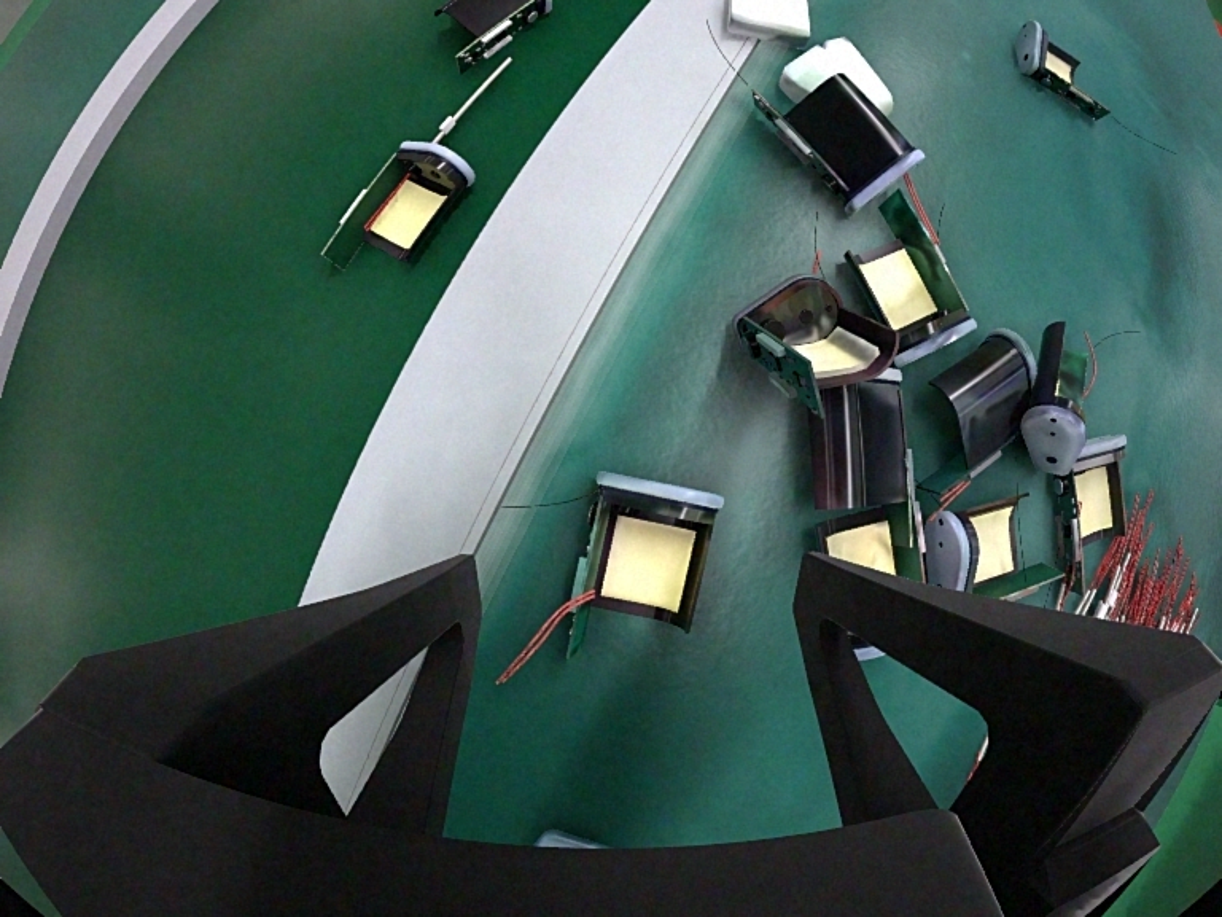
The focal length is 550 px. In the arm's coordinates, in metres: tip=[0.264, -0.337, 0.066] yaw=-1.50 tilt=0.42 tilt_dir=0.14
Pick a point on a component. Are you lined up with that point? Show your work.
Component: pixel (654, 562)
Spot straight below the gripper: (635, 552)
Offset right in the picture ≈ 0.005 m
Offset up in the picture ≈ -0.003 m
Picture right, in the arm's axes = (cos(yaw), sin(yaw)) = (cos(-1.50), sin(-1.50)) = (0.071, -0.997)
Picture up, in the arm's axes = (-sin(yaw), cos(yaw)) = (0.997, 0.071)
Move = offset right × picture right + offset up × picture up = 0.005 × (0.071, -0.997) + (-0.003) × (0.997, 0.071) = (-0.003, -0.005) m
Target = tip + move = (0.264, -0.337) + (-0.003, -0.005) = (0.261, -0.342) m
Length of the move = √((-0.003)² + (-0.005)²) = 0.006 m
Lined up (within 0.02 m)? 0.006 < 0.02, so yes
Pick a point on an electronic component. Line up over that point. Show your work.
Electronic component: pixel (985, 551)
Spot straight below the gripper: (635, 552)
Offset right in the picture ≈ 0.121 m
Offset up in the picture ≈ -0.005 m
Picture right, in the arm's axes = (cos(yaw), sin(yaw)) = (cos(-1.50), sin(-1.50)) = (0.071, -0.997)
Picture up, in the arm's axes = (-sin(yaw), cos(yaw)) = (0.997, 0.071)
Move = offset right × picture right + offset up × picture up = 0.121 × (0.071, -0.997) + (-0.005) × (0.997, 0.071) = (0.004, -0.121) m
Target = tip + move = (0.264, -0.337) + (0.004, -0.121) = (0.268, -0.458) m
Length of the move = √(0.004² + (-0.121)²) = 0.121 m
Lined up already (within 0.02 m)? 0.121 ≥ 0.02, so no
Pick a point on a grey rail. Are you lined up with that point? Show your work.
Grey rail: pixel (398, 499)
Spot straight below the gripper: (635, 552)
Offset right in the picture ≈ -0.076 m
Offset up in the picture ≈ 0.014 m
Picture right, in the arm's axes = (cos(yaw), sin(yaw)) = (cos(-1.50), sin(-1.50)) = (0.071, -0.997)
Picture up, in the arm's axes = (-sin(yaw), cos(yaw)) = (0.997, 0.071)
Move = offset right × picture right + offset up × picture up = -0.076 × (0.071, -0.997) + 0.014 × (0.997, 0.071) = (0.009, 0.077) m
Target = tip + move = (0.264, -0.337) + (0.009, 0.077) = (0.273, -0.260) m
Length of the move = √(0.009² + 0.077²) = 0.078 m
Lined up (within 0.02 m)? 0.078 ≥ 0.02, so no
